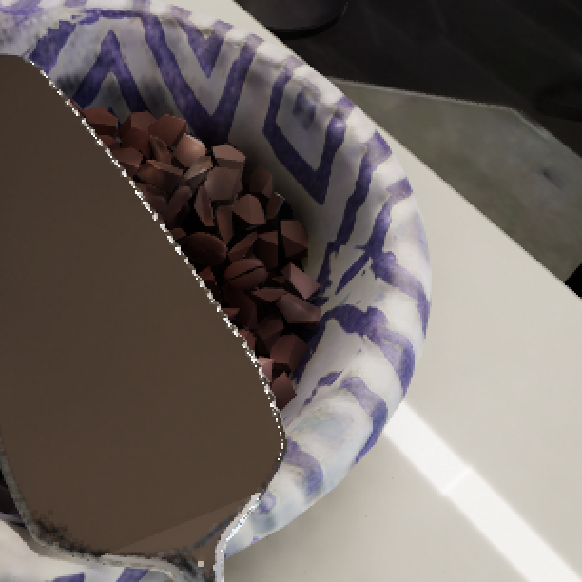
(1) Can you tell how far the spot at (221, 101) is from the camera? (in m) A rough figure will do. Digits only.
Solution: 0.19
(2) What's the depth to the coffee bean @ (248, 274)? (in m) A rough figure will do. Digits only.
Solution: 0.18
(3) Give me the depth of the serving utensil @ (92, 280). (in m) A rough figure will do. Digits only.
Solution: 0.13
